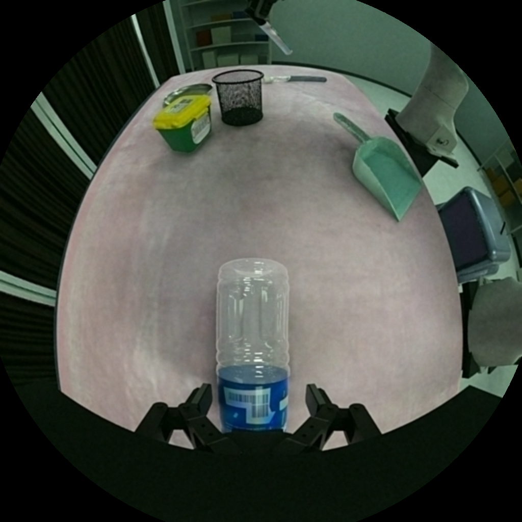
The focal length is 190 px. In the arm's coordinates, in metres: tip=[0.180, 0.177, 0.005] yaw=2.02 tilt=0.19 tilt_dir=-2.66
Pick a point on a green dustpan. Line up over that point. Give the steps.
Green dustpan: at (391, 162)
Where the gripper would land: (259, 382)
Gap right in the picture: about 0.247 m
Gap up in the picture: about 0.327 m
Picture right, in the arm's axes = (cos(yaw), sin(yaw)) = (cos(2.02), sin(2.02)) = (-0.434, 0.901)
Picture up, in the arm's axes = (-sin(yaw), cos(yaw)) = (-0.901, -0.434)
Move = gap right * picture right + gap up * picture up = 0.247 * (-0.434, 0.901) + 0.327 * (-0.901, -0.434) = (-0.402, 0.081) m
New position = tip + move = (0.180, 0.177) + (-0.402, 0.081) = (-0.222, 0.258) m
Distance to move = sqrt((-0.402)^2 + 0.081^2) = 0.410 m
Lined up already (within 0.02 m)? 0.410 >= 0.02, so no
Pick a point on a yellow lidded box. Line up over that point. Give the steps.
Yellow lidded box: at (193, 134)
Where the gripper would land: (259, 382)
Gap right in the picture: about -0.103 m
Gap up in the picture: about 0.328 m
Picture right, in the arm's axes = (cos(yaw), sin(yaw)) = (cos(2.02), sin(2.02)) = (-0.434, 0.901)
Picture up, in the arm's axes = (-sin(yaw), cos(yaw)) = (-0.901, -0.434)
Move = gap right * picture right + gap up * picture up = -0.103 * (-0.434, 0.901) + 0.328 * (-0.901, -0.434) = (-0.251, -0.235) m
New position = tip + move = (0.180, 0.177) + (-0.251, -0.235) = (-0.071, -0.058) m
Distance to move = sqrt((-0.251)^2 + (-0.235)^2) = 0.344 m
Lined up already (within 0.02 m)? 0.344 >= 0.02, so no
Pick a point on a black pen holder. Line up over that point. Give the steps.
Black pen holder: at (238, 122)
Where the gripper would land: (259, 382)
Gap right in the picture: about -0.041 m
Gap up in the picture: about 0.396 m
Picture right, in the arm's axes = (cos(yaw), sin(yaw)) = (cos(2.02), sin(2.02)) = (-0.434, 0.901)
Picture up, in the arm's axes = (-sin(yaw), cos(yaw)) = (-0.901, -0.434)
Move = gap right * picture right + gap up * picture up = -0.041 * (-0.434, 0.901) + 0.396 * (-0.901, -0.434) = (-0.339, -0.209) m
New position = tip + move = (0.180, 0.177) + (-0.339, -0.209) = (-0.159, -0.032) m
Distance to move = sqrt((-0.339)^2 + (-0.209)^2) = 0.398 m
Lined up already (within 0.02 m)? 0.398 >= 0.02, so no
